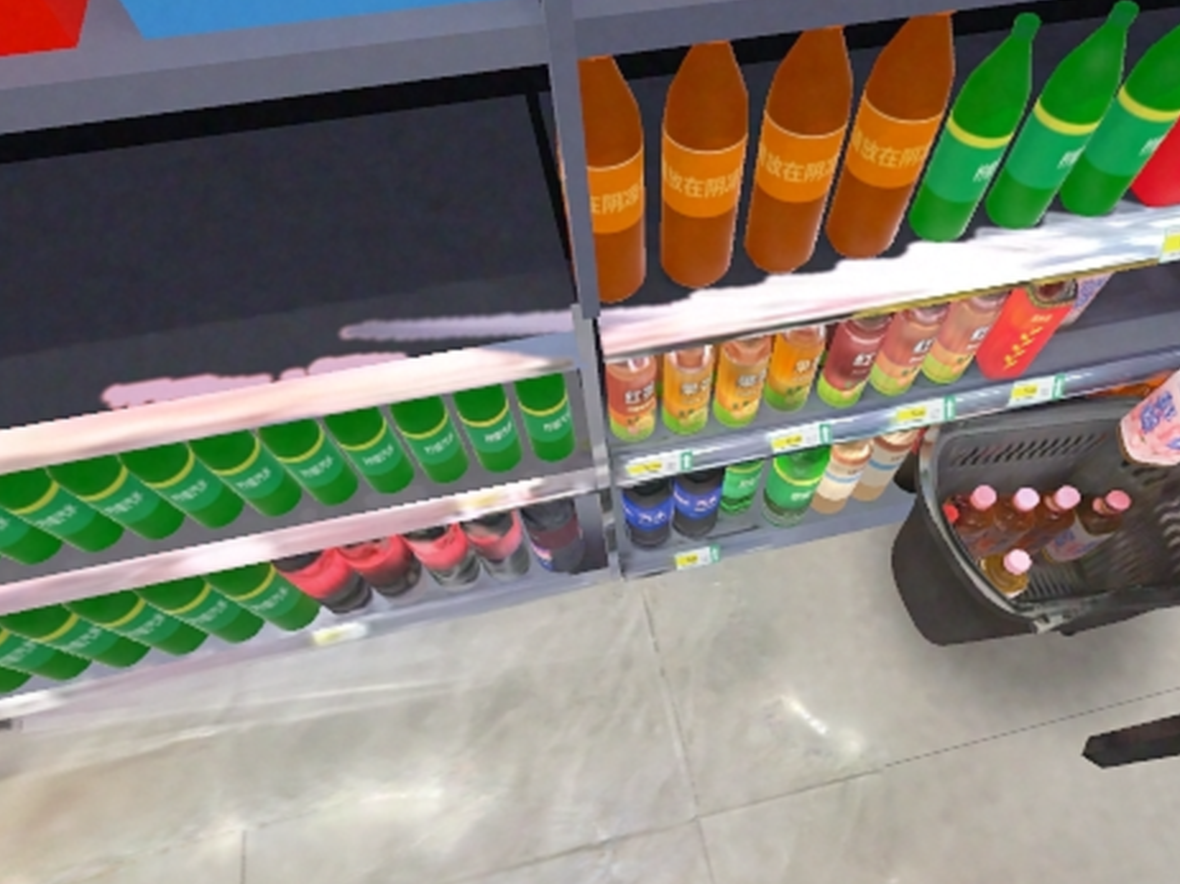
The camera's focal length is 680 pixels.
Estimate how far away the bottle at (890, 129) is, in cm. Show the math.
Real size ≈ 7.7 cm
Edges: (855, 118), (932, 144)
Size in pixels = √((932 − 855)² + (144 − 118)²) = 81 px
Depth = focal length × real size ÷ size in pixels = 680 × 7.7 ÷ 81 = 64.6 cm
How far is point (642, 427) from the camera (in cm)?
96.4
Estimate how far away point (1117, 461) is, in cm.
127.6
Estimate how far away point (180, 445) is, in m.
0.817
